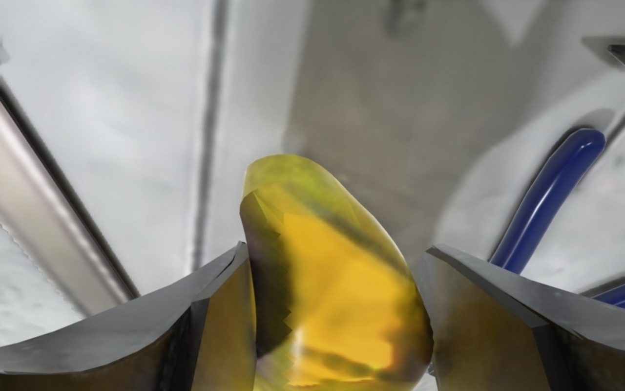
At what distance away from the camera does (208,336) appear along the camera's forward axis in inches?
2.50

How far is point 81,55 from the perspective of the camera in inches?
4.04

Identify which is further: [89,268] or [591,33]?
[89,268]

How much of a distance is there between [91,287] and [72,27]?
0.275 ft

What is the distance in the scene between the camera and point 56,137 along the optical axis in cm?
11.7

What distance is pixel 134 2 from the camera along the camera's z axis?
96mm

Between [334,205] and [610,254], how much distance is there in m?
0.117

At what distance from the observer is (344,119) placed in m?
0.118

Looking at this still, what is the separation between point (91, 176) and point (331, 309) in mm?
70

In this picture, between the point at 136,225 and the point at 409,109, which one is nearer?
the point at 409,109

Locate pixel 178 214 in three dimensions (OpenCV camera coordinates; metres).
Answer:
(-0.036, 0.005, 0.137)

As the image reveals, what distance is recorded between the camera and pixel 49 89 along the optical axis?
0.354 feet

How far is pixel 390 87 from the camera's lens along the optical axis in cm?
11.2

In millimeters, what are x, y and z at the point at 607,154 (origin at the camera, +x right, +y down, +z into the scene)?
(74, -10, 130)

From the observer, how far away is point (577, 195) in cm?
14.1

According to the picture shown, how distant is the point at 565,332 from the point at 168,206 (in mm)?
103

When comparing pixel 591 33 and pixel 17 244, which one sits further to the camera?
pixel 17 244

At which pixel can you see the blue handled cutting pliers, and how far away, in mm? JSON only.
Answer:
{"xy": [529, 228], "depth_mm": 137}
